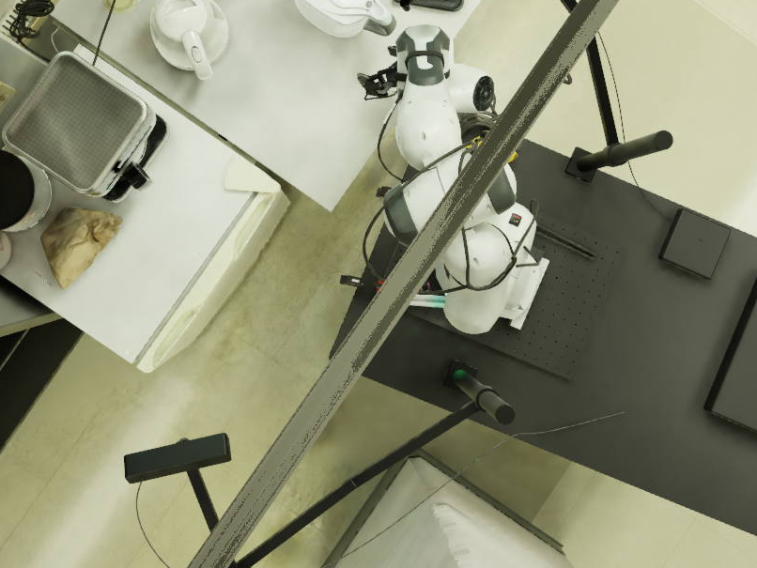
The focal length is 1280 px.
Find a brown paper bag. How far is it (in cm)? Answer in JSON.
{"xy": [73, 256], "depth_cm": 258.2}
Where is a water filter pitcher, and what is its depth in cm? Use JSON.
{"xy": [337, 29], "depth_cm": 271.0}
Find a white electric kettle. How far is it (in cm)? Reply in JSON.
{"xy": [177, 33], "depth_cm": 257.7}
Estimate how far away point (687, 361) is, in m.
2.787
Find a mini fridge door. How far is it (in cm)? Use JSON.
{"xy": [186, 322], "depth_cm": 269.3}
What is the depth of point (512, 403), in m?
2.746
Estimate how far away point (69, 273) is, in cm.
259.1
